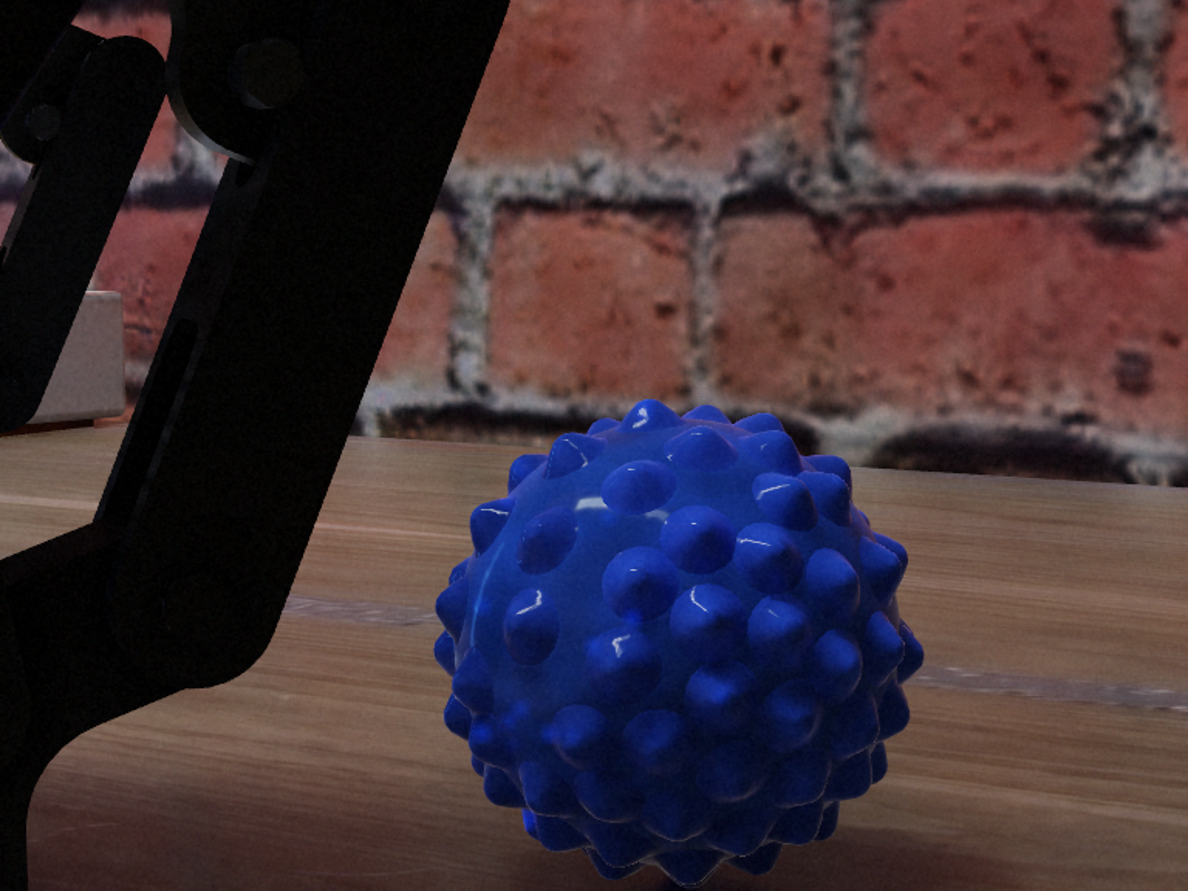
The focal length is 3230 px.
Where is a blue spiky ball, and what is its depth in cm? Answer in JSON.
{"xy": [695, 653], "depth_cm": 39.8}
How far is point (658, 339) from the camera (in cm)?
98.7
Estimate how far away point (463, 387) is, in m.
1.05
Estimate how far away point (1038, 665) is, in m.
0.59
